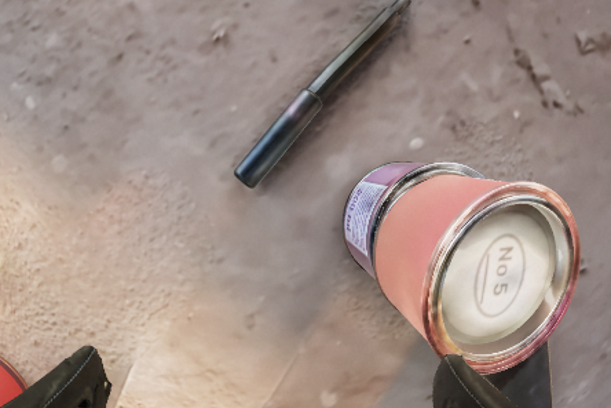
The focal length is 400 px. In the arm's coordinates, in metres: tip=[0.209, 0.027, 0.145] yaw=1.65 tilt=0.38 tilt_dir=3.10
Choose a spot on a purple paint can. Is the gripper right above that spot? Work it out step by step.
Purple paint can: pixel (358, 228)
Where the gripper would land: (261, 237)
Gap right in the picture ≈ 0.053 m
Gap up in the picture ≈ 0.014 m
Picture right, in the arm's axes = (cos(yaw), sin(yaw)) = (cos(1.65), sin(1.65)) = (-0.079, 0.997)
Picture up, in the arm's axes = (-sin(yaw), cos(yaw)) = (-0.997, -0.079)
Move = gap right * picture right + gap up * picture up = 0.053 * (-0.079, 0.997) + 0.014 * (-0.997, -0.079) = (-0.018, 0.052) m
New position = tip + move = (0.209, 0.027) + (-0.018, 0.052) = (0.191, 0.079) m
Distance to move = sqrt((-0.018)^2 + 0.052^2) = 0.055 m
Lined up (within 0.02 m)? 0.055 >= 0.02, so no
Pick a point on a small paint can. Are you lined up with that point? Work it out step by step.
Small paint can: pixel (452, 286)
Where the gripper would land: (261, 237)
Gap right in the picture ≈ 0.071 m
Gap up in the picture ≈ 0.007 m (measured parallel to the ground, though from here the point appears below the landing spot)
Picture right, in the arm's axes = (cos(yaw), sin(yaw)) = (cos(1.65), sin(1.65)) = (-0.079, 0.997)
Picture up, in the arm's axes = (-sin(yaw), cos(yaw)) = (-0.997, -0.079)
Move = gap right * picture right + gap up * picture up = 0.071 * (-0.079, 0.997) + 0.007 * (-0.997, -0.079) = (-0.013, 0.070) m
New position = tip + move = (0.209, 0.027) + (-0.013, 0.070) = (0.196, 0.097) m
Distance to move = sqrt((-0.013)^2 + 0.070^2) = 0.071 m
Lined up (within 0.02 m)? 0.071 >= 0.02, so no
